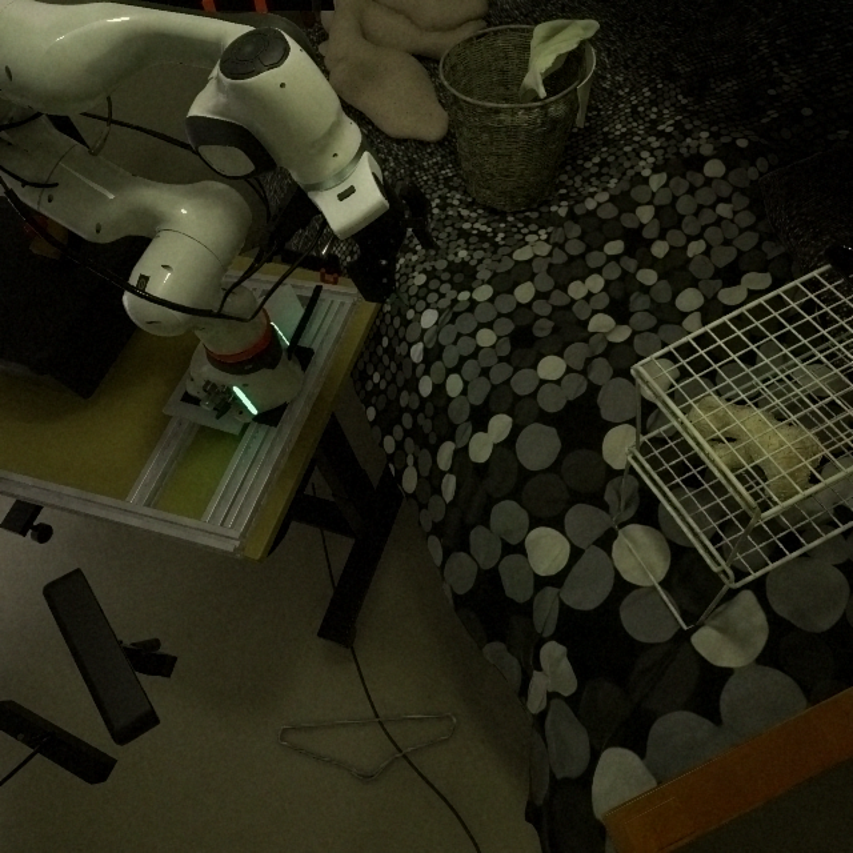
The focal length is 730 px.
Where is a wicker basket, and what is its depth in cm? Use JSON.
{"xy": [525, 168], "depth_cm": 142.3}
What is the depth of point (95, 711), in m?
1.948
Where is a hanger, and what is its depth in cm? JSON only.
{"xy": [336, 723], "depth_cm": 182.8}
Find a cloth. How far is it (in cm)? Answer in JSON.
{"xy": [555, 36], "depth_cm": 133.8}
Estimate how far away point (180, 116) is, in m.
2.216
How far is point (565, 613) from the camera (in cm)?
115.0
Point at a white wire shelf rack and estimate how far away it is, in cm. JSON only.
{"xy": [729, 581], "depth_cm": 92.5}
